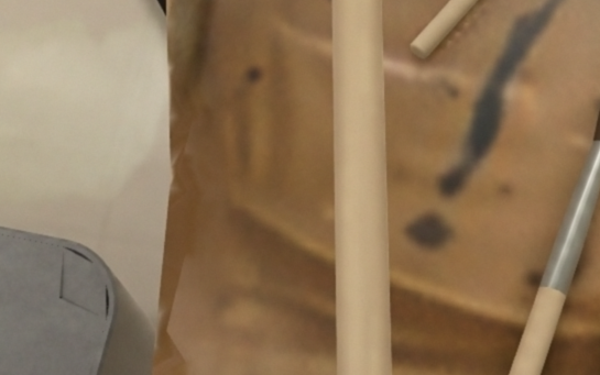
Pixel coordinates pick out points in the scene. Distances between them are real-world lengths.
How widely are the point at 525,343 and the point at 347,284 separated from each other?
0.106 metres

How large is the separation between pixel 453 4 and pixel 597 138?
0.143 ft

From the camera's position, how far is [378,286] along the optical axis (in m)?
0.121

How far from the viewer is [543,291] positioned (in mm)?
221

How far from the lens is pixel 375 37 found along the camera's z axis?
0.430ft

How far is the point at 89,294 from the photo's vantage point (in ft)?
2.523

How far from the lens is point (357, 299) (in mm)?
120

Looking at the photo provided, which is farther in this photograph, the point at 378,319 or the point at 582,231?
the point at 582,231

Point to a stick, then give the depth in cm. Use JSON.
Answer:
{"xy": [449, 20], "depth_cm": 24.1}

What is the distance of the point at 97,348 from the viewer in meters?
0.756

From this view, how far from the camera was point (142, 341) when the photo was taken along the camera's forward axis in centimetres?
86.4

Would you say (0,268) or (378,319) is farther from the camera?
(0,268)

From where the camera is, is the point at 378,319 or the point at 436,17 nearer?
the point at 378,319

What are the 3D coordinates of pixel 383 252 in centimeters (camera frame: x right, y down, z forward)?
(0.9, 0.7, 12.3)

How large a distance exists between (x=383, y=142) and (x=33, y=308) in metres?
0.674

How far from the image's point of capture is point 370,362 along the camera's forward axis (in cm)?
11.8

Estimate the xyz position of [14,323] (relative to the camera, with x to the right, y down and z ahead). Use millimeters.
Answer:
(-197, 94, 763)

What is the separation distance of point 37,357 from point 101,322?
48 mm
